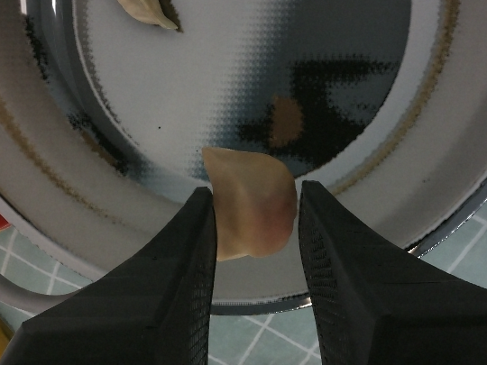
As viewed from the wrist camera, by how much is the beige dumpling at x=145, y=1 above or below the gripper's line? Give it in centimetres. Return JSON. Positive means up.
=> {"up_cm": 5.4}
In gripper-forward terms, how far away is the beige dumpling at x=145, y=1 from the tips? Give it in centimetres. Return JSON.
=> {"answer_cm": 10.9}
Side of the beige dumpling at x=145, y=1 with respect to the end effector: left or right? Return JSON.
=> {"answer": "left"}
